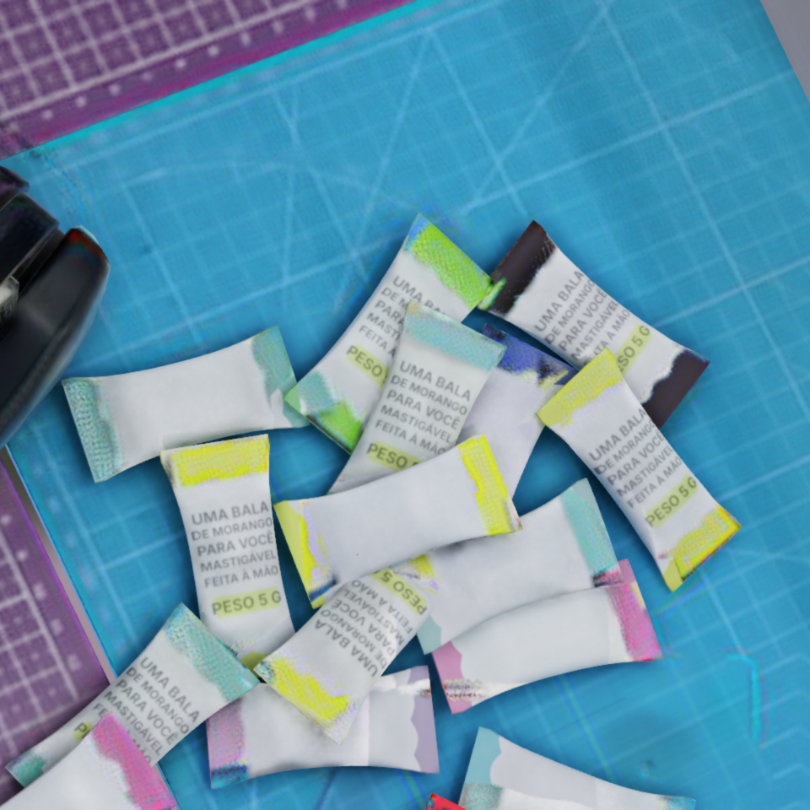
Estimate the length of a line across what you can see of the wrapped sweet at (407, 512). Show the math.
Real span ≈ 5.8 cm
Opposite edges: (292, 556), (501, 477)
Span in the image = √((501 − 292)² + (556 − 477)²) = 223 px
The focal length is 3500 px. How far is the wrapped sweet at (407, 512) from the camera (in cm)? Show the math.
Distance from the camera = focal length × real span ÷ span in the image = 3500 × 5.8 ÷ 223 = 91.0 cm
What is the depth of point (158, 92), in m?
0.92
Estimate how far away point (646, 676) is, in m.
0.92
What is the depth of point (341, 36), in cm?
93.8
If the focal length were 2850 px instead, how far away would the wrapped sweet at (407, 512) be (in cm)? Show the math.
Distance from the camera = focal length × real span ÷ span in the image = 2850 × 5.8 ÷ 223 = 74.1 cm
